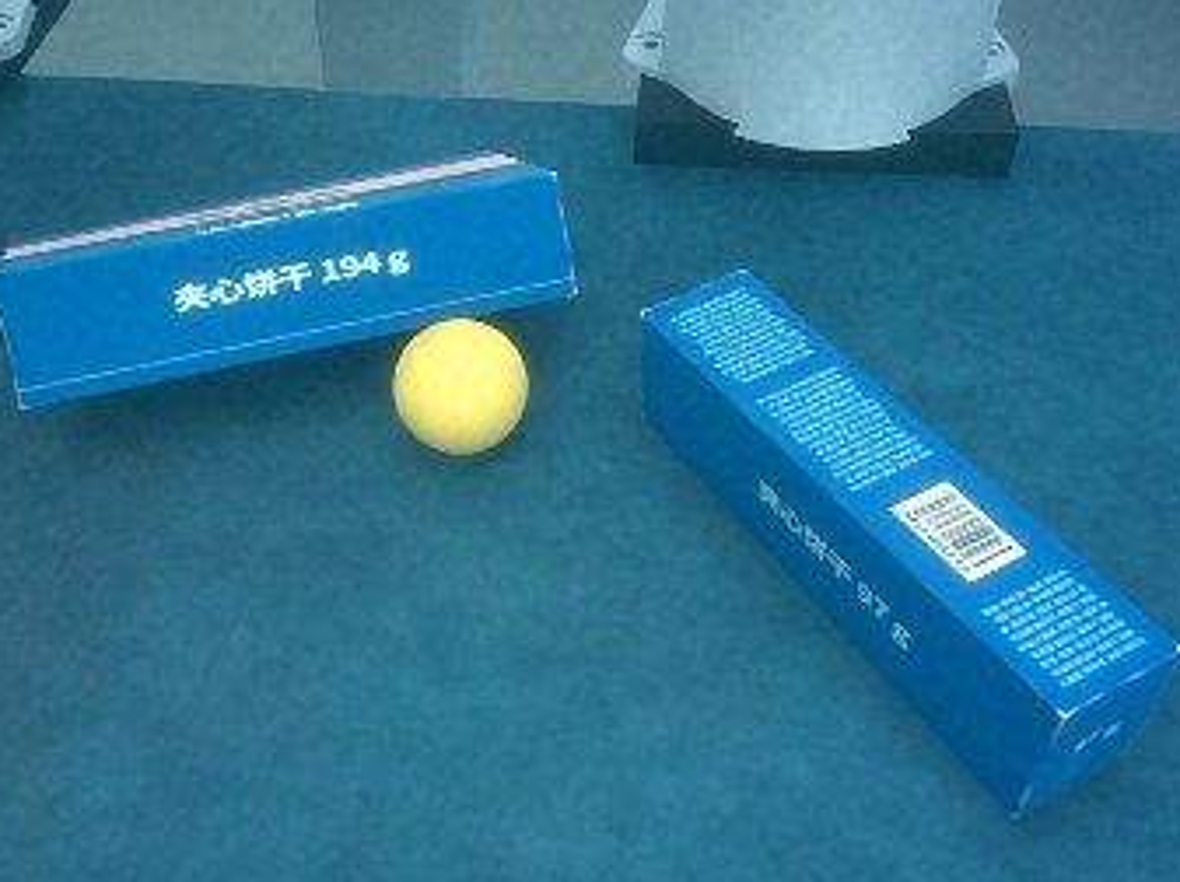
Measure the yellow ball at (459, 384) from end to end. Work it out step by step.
True span ≈ 4.9 cm
Endpoints: (431, 327), (490, 447)
Span in pixels = sqrt((490 - 431)^2 + (447 - 327)^2) = 134 px
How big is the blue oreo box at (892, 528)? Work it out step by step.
True span ≈ 20.7 cm
Endpoints: (665, 301), (1119, 755)
Span in pixels = sqrt((1119 - 665)^2 + (755 - 301)^2) = 642 px
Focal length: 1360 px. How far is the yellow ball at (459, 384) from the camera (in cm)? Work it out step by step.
Depth = focal length * true span / span in pixels = 1360 * 4.9 / 134 = 49.7 cm
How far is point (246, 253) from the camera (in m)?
0.478
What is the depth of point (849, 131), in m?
0.606
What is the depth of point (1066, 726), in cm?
36.3
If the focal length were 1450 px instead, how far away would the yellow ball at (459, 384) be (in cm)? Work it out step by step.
Depth = focal length * true span / span in pixels = 1450 * 4.9 / 134 = 53.0 cm
